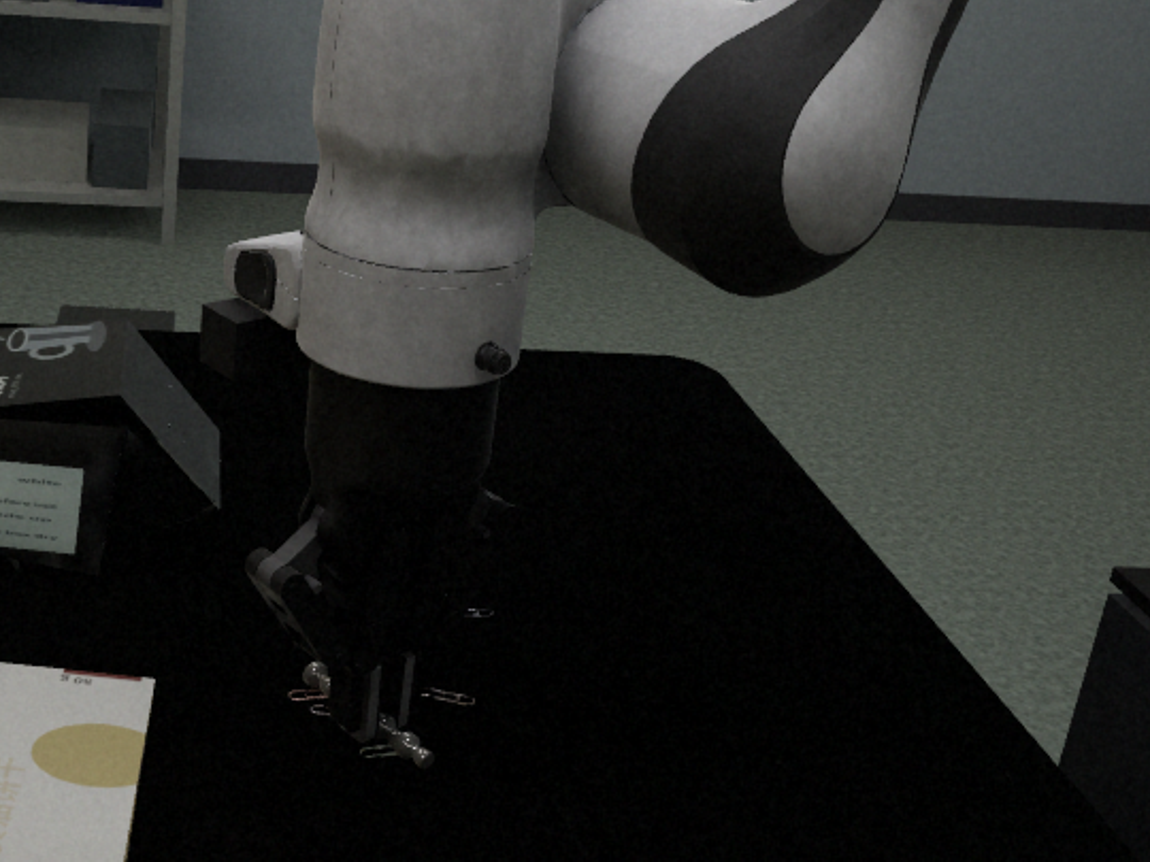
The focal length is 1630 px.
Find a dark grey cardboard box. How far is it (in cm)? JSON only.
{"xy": [41, 475], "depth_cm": 82.6}
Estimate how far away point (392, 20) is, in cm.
55.4
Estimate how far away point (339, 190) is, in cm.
59.0
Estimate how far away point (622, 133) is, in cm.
57.6
